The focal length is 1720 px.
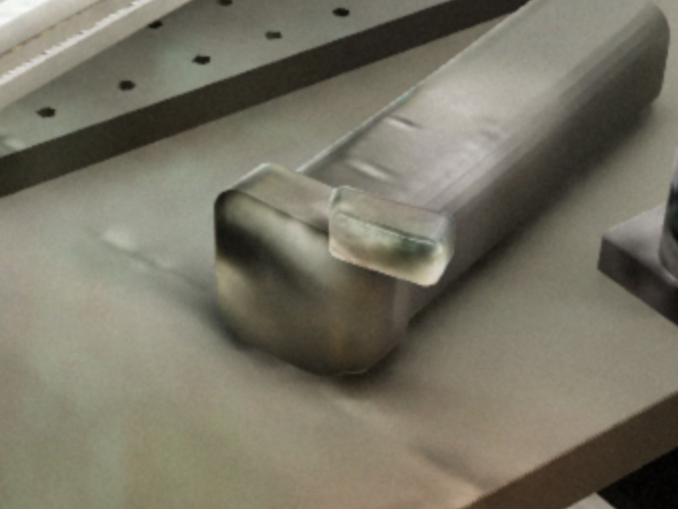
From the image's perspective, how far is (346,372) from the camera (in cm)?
39.9

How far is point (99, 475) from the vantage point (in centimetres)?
37.5

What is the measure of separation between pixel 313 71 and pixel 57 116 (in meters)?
0.081

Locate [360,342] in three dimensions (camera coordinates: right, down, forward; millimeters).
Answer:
(5, 20, 393)

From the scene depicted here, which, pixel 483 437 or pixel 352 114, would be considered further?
pixel 352 114

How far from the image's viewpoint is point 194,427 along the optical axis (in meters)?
0.389

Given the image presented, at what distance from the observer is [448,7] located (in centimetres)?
53.3

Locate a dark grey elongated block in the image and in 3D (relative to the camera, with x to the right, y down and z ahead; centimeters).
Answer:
(368, 219), at (0.6, -0.8, 37.3)

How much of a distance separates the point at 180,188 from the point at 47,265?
48 mm

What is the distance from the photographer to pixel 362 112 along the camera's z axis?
1.644 feet

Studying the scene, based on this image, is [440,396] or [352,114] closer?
[440,396]

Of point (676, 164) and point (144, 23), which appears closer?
point (676, 164)

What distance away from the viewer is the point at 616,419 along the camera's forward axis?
395mm

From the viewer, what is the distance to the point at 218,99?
492mm

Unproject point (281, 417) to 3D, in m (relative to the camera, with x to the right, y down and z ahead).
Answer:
(-0.013, 0.037, 0.392)

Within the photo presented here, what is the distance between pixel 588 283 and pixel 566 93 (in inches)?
2.04

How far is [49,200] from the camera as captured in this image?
0.460m

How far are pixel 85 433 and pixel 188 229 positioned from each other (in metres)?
0.082
